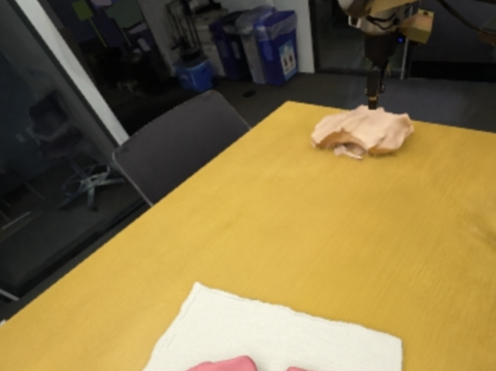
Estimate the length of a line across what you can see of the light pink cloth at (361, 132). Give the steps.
Actual size: about 13.4 cm
Edge pixels: (355, 109), (367, 154)
Apparent size = sqrt((367 - 355)^2 + (154 - 109)^2) = 47 px
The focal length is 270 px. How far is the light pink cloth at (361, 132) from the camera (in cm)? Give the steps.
Distance from the camera = focal length * actual size / apparent size = 270 * 13.4 / 47 = 77.0 cm
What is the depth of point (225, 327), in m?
0.510
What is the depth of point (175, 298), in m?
0.582
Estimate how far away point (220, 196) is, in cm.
78.7
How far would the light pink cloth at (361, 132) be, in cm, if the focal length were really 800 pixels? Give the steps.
Distance from the camera = focal length * actual size / apparent size = 800 * 13.4 / 47 = 228.1 cm
